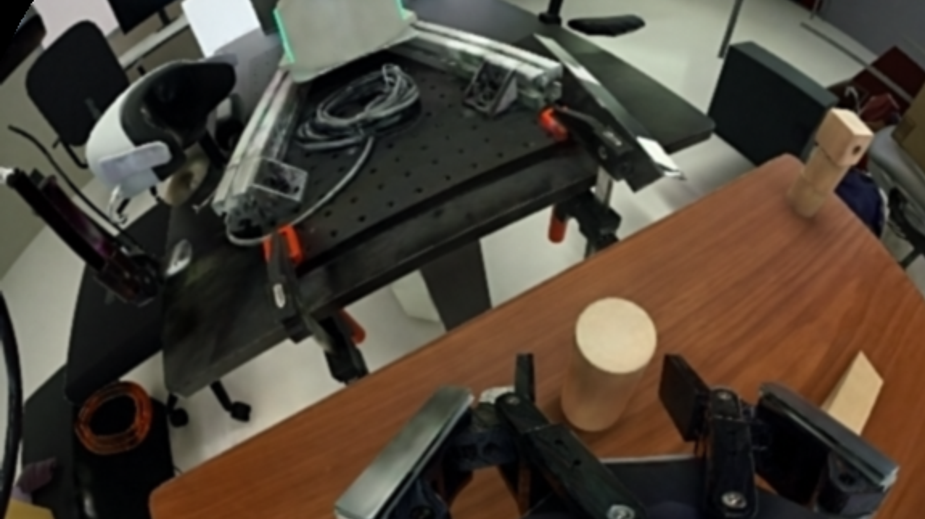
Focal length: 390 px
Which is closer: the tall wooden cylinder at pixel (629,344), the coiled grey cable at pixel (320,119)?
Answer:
The tall wooden cylinder is nearer the lens.
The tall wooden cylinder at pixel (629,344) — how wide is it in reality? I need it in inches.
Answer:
I'd estimate 1.1 inches.
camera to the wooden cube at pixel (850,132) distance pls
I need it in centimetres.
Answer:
Maybe 17.1 centimetres.
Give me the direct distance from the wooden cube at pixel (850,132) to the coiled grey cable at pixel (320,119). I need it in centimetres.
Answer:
Around 44.5 centimetres, point to point.
